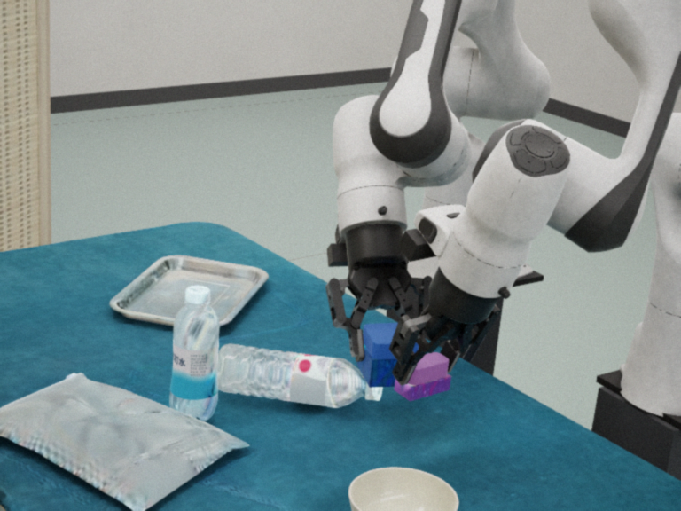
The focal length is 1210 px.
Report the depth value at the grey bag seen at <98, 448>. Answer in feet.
Close to 4.6 ft.
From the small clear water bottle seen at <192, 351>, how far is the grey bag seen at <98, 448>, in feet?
Roughly 0.5 ft.
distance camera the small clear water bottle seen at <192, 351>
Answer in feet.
Around 4.9 ft.
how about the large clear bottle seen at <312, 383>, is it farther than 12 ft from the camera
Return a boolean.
False
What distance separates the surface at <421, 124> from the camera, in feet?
Its depth is about 4.8 ft.
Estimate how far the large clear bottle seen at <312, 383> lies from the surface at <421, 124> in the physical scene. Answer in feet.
Around 1.2 ft, point to point.
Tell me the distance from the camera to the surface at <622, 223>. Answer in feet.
Roughly 4.2 ft from the viewpoint.
